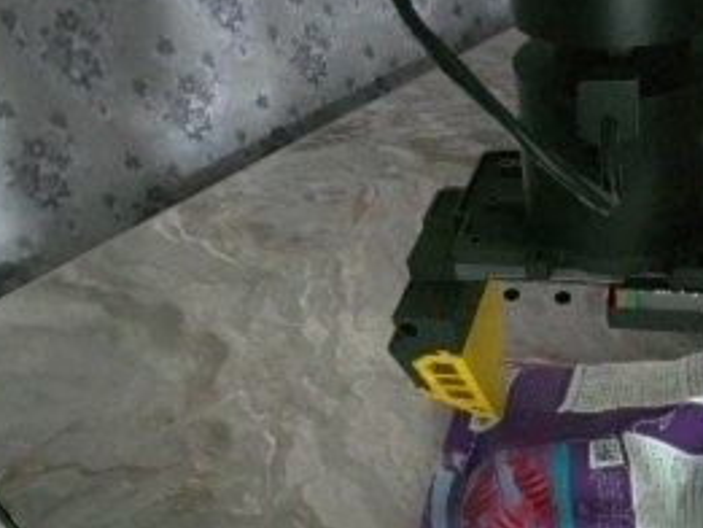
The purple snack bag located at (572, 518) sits 239 mm from the camera.
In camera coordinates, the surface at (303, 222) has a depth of 513 mm.
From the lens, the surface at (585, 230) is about 191 mm away.
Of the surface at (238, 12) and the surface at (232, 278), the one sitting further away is the surface at (238, 12).
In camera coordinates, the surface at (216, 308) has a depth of 456 mm.
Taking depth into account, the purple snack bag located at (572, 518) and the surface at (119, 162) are 460 mm apart.
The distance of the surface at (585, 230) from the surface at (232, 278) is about 314 mm.
